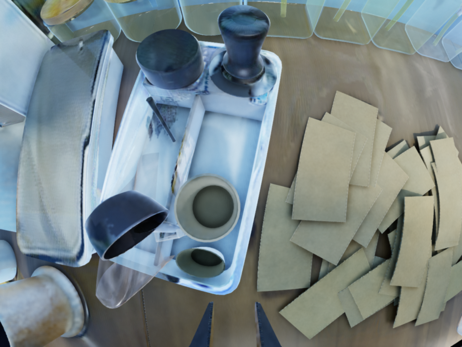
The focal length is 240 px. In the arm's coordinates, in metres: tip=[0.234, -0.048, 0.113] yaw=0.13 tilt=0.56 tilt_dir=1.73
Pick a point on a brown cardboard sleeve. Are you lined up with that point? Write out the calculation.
Brown cardboard sleeve: at (336, 149)
Where the gripper would land: (235, 263)
Error right in the picture ≈ 0.117 m
Error up in the picture ≈ 0.112 m
Picture right, in the arm's axes = (cos(yaw), sin(yaw)) = (cos(0.13), sin(0.13)) = (0.992, 0.130)
Picture up, in the arm's axes = (-sin(yaw), cos(yaw)) = (-0.130, 0.992)
Move = error right × picture right + error up × picture up = 0.117 × (0.992, 0.130) + 0.112 × (-0.130, 0.992) = (0.102, 0.126) m
Goal = tip + move = (0.234, -0.048) + (0.102, 0.126) = (0.336, 0.078) m
Length of the move = √(0.102² + 0.126²) = 0.162 m
Lined up (within 0.02 m)? 0.162 ≥ 0.02, so no
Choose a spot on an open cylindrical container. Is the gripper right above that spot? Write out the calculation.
Open cylindrical container: at (213, 198)
Where the gripper would land: (235, 263)
Error right in the picture ≈ -0.022 m
Error up in the picture ≈ 0.058 m
Picture right, in the arm's axes = (cos(yaw), sin(yaw)) = (cos(0.13), sin(0.13)) = (0.992, 0.130)
Picture up, in the arm's axes = (-sin(yaw), cos(yaw)) = (-0.130, 0.992)
Move = error right × picture right + error up × picture up = -0.022 × (0.992, 0.130) + 0.058 × (-0.130, 0.992) = (-0.029, 0.055) m
Goal = tip + move = (0.234, -0.048) + (-0.029, 0.055) = (0.205, 0.007) m
Length of the move = √((-0.029)² + 0.055²) = 0.062 m
Lined up (within 0.02 m)? 0.062 ≥ 0.02, so no
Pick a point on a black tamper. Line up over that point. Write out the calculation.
Black tamper: at (238, 59)
Where the gripper would land: (235, 263)
Error right in the picture ≈ 0.004 m
Error up in the picture ≈ 0.166 m
Picture right, in the arm's axes = (cos(yaw), sin(yaw)) = (cos(0.13), sin(0.13)) = (0.992, 0.130)
Picture up, in the arm's axes = (-sin(yaw), cos(yaw)) = (-0.130, 0.992)
Move = error right × picture right + error up × picture up = 0.004 × (0.992, 0.130) + 0.166 × (-0.130, 0.992) = (-0.018, 0.165) m
Goal = tip + move = (0.234, -0.048) + (-0.018, 0.165) = (0.216, 0.117) m
Length of the move = √((-0.018)² + 0.165²) = 0.166 m
Lined up before the move (within 0.02 m)? 0.166 ≥ 0.02, so no
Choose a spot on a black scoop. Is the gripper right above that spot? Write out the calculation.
Black scoop: at (111, 222)
Where the gripper would land: (235, 263)
Error right in the picture ≈ -0.055 m
Error up in the picture ≈ 0.040 m
Picture right, in the arm's axes = (cos(yaw), sin(yaw)) = (cos(0.13), sin(0.13)) = (0.992, 0.130)
Picture up, in the arm's axes = (-sin(yaw), cos(yaw)) = (-0.130, 0.992)
Move = error right × picture right + error up × picture up = -0.055 × (0.992, 0.130) + 0.040 × (-0.130, 0.992) = (-0.060, 0.033) m
Goal = tip + move = (0.234, -0.048) + (-0.060, 0.033) = (0.174, -0.015) m
Length of the move = √((-0.060)² + 0.033²) = 0.068 m
Lined up (within 0.02 m)? 0.068 ≥ 0.02, so no
